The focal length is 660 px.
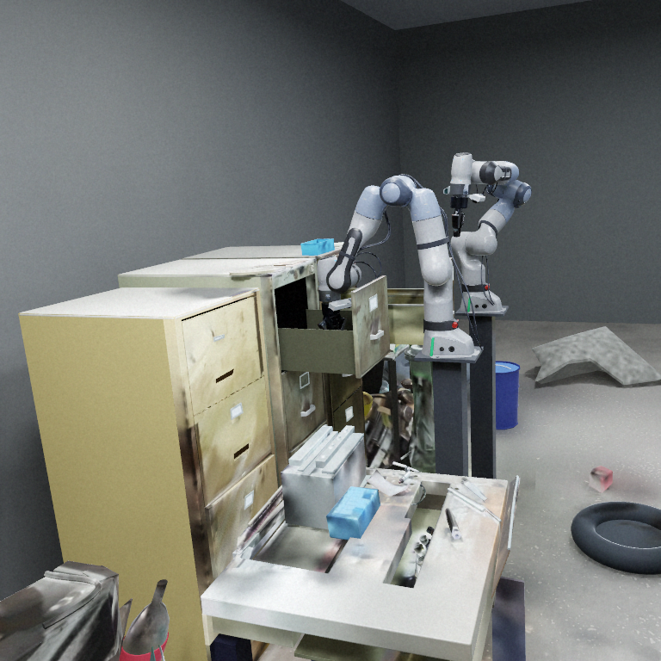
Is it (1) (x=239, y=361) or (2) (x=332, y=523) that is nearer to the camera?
(2) (x=332, y=523)

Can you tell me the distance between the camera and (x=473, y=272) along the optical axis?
318.8 cm

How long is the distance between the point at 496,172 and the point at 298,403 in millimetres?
1294

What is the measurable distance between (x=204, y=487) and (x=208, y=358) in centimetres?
42.8

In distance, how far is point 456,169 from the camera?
284.3cm

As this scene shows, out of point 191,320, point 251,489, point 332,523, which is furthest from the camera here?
point 251,489

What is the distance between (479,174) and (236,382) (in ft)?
4.579

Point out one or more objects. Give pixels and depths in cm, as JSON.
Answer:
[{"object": "blue box", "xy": [306, 249], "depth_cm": 292.0}, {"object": "blue case", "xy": [359, 502], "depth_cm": 177.1}, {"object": "cream drawer", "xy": [213, 345], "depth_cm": 221.9}]

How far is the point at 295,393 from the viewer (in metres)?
2.702

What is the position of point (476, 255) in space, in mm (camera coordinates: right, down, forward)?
(702, -362, 3194)

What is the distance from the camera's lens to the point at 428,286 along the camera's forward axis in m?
2.545

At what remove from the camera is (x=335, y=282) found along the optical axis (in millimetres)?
2536

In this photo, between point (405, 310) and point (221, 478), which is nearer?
point (221, 478)

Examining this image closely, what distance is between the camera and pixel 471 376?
3.314 meters

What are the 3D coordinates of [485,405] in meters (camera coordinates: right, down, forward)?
(0.778, 0.377, 3.323)

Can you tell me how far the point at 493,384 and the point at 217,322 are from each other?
1.644 metres

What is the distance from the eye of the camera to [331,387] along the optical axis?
302.3cm

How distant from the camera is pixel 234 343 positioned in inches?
92.16
